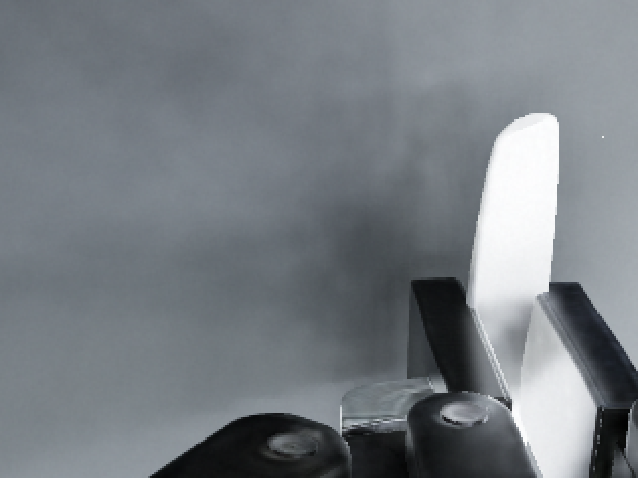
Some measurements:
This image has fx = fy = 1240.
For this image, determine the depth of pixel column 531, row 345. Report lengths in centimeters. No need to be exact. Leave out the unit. 17
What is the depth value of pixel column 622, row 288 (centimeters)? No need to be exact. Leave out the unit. 21
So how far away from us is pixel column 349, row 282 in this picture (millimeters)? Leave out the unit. 173
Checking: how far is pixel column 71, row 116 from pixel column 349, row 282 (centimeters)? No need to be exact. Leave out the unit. 5
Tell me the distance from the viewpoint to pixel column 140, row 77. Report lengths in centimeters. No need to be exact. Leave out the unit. 14
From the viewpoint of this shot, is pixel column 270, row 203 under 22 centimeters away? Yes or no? yes
